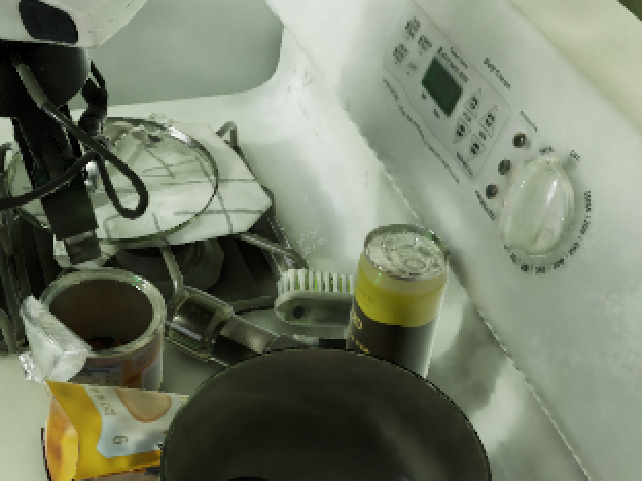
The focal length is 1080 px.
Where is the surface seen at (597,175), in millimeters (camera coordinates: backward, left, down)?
(-570, -144, -34)

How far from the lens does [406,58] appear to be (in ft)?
2.420

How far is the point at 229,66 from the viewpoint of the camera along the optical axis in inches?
42.13

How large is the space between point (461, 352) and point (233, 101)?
38.5 centimetres

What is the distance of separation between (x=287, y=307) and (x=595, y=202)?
292mm

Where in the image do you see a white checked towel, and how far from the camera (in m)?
(243,212), 0.842 m

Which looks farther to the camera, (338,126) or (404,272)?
(338,126)

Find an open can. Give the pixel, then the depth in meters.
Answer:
(68, 358), 0.673 meters

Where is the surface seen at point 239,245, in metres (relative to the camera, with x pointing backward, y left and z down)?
(-0.914, 0.069, 0.004)

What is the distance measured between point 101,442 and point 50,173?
0.156 meters

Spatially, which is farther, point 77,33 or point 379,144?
point 379,144

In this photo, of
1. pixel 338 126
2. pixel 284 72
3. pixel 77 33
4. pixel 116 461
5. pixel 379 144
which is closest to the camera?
pixel 77 33

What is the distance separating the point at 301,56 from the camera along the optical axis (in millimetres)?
996

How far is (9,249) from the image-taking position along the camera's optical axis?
0.834 m

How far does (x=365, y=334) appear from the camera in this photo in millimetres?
678

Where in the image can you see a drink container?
(377, 319)

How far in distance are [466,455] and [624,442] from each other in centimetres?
8.3

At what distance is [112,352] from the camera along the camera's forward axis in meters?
0.682

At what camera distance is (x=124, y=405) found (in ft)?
2.115

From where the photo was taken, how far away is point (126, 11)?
21.26 inches

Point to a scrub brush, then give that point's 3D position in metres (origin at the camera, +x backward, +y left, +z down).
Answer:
(311,299), at (-0.791, 0.007, 0.043)
